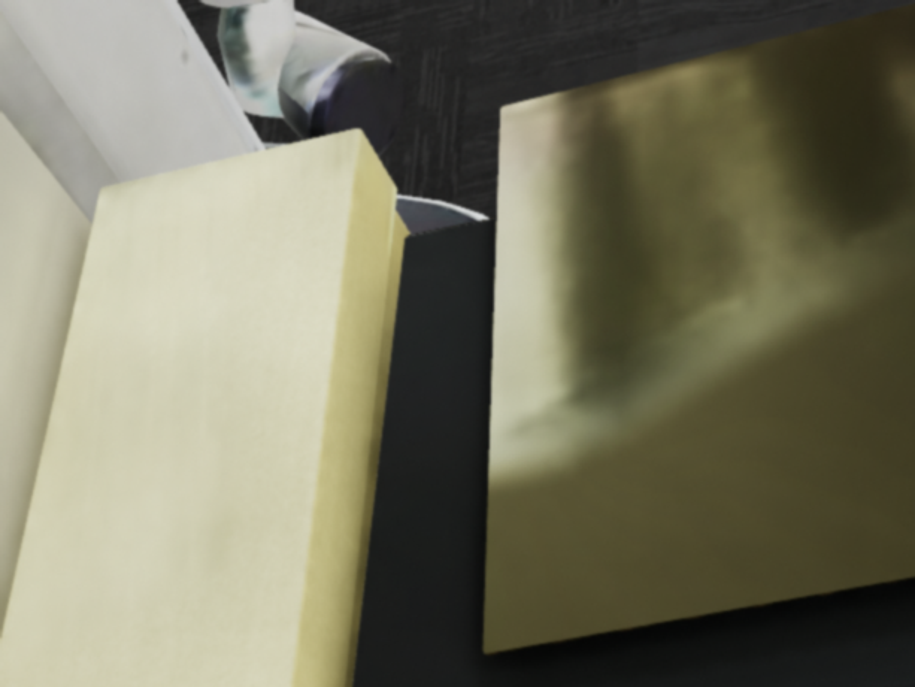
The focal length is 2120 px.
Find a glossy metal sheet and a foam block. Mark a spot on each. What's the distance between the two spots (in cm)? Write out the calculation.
Glossy metal sheet: pixel (670, 318), depth ≈ 96.4 cm
Foam block: pixel (230, 348), depth ≈ 107.0 cm
Offset in the image plane ≈ 21.8 cm
Depth offset = 107.0 - 96.4 = 10.6 cm
Distance = √(offset in the image plane² + depth offset²) = √(21.8² + 10.6²) = 24.2 cm
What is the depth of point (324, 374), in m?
1.04
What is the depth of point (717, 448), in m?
0.91
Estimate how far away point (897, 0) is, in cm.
253.1
